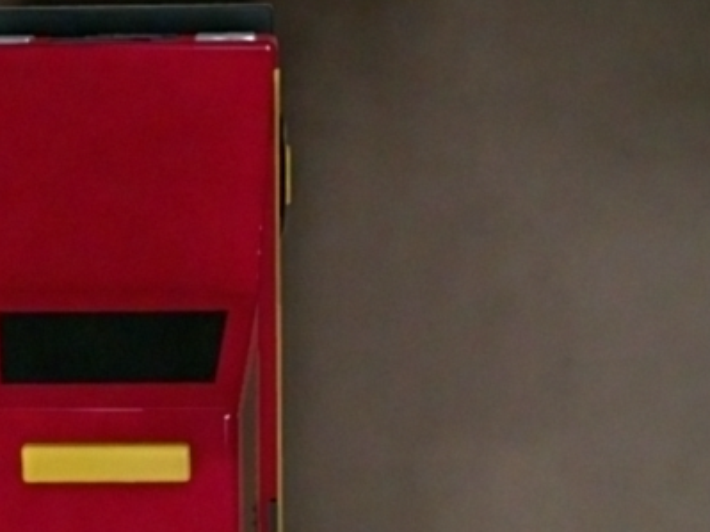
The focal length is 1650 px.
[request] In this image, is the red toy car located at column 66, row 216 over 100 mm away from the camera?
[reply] Yes.
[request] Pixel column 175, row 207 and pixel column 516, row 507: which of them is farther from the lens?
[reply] Pixel column 516, row 507.
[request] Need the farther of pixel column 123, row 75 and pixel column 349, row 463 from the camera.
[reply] Pixel column 349, row 463.
